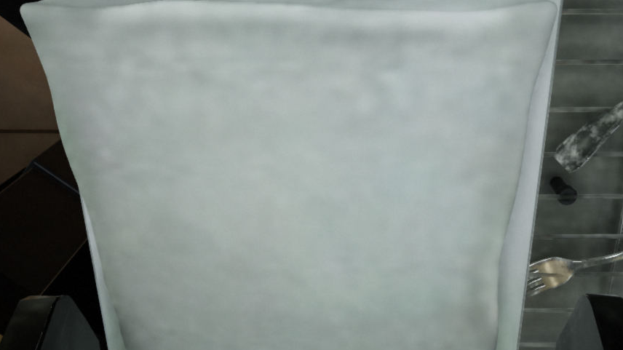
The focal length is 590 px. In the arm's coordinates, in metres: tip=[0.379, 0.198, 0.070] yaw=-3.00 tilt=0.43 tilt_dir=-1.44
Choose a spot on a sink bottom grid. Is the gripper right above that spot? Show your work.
Sink bottom grid: pixel (567, 191)
Where the gripper would land: (328, 240)
Gap right in the image: about 0.135 m
Gap up in the image: about -0.089 m (measured parallel to the ground, though from here the point appears above the landing spot)
Image right, in the arm's axes = (cos(yaw), sin(yaw)) = (cos(-3.00), sin(-3.00)) = (-0.990, -0.141)
Image up, in the arm's axes = (-sin(yaw), cos(yaw)) = (0.141, -0.990)
Move = gap right * image right + gap up * image up = 0.135 * (-0.990, -0.141) + (-0.089) * (0.141, -0.990) = (-0.146, 0.069) m
Goal = tip + move = (0.379, 0.198) + (-0.146, 0.069) = (0.233, 0.267) m
Distance to move = sqrt((-0.146)^2 + 0.069^2) = 0.161 m
Lined up (within 0.02 m)? 0.161 >= 0.02, so no
